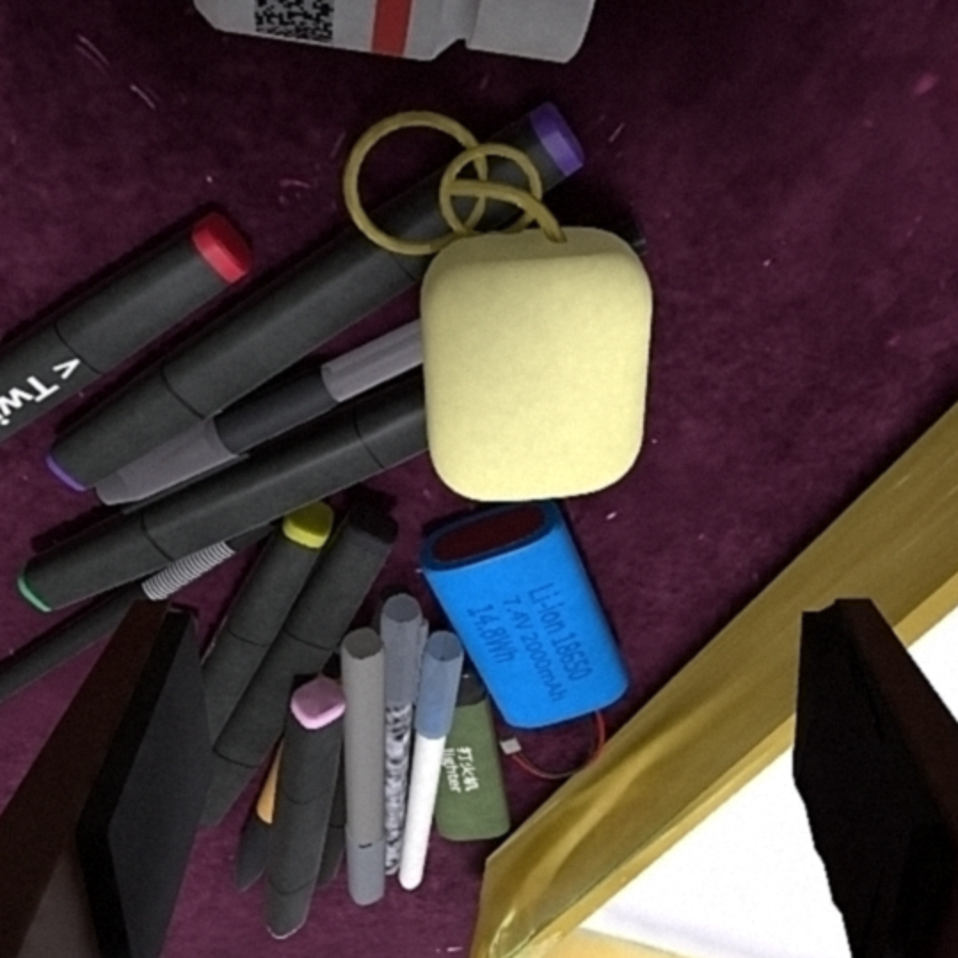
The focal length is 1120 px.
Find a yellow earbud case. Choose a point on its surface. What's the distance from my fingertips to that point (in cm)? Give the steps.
Where the fingertips would meet: pixel (501, 691), depth ≈ 13.9 cm
Yellow earbud case: pixel (503, 390), depth ≈ 22.1 cm
Ahead = object depth - fingertip depth = 22.1 - 13.9 = 8.2 cm
Right of the fingertips ≈ 0.3 cm
Down from the fingertips ≈ -4.3 cm
Distance = sqrt(ahead^2 + right^2 + down^2) = sqrt(8.2^2 + 0.3^2 + (-4.3)^2) = 9.3 cm
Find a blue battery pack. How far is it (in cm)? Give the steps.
Pixel: (535, 564)
Edges: (474, 665), (602, 610)
Span in the image = sqrt((602 - 474)^2 + (665 - 610)^2) = 139 px
Real span ≈ 3.7 cm
Distance = focal length * real span / span in the image = 1120 * 3.7 / 139 = 29.8 cm
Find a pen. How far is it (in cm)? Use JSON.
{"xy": [361, 365], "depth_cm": 24.7}
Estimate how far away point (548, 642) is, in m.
0.292
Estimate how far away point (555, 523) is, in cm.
27.4
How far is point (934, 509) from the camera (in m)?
0.261
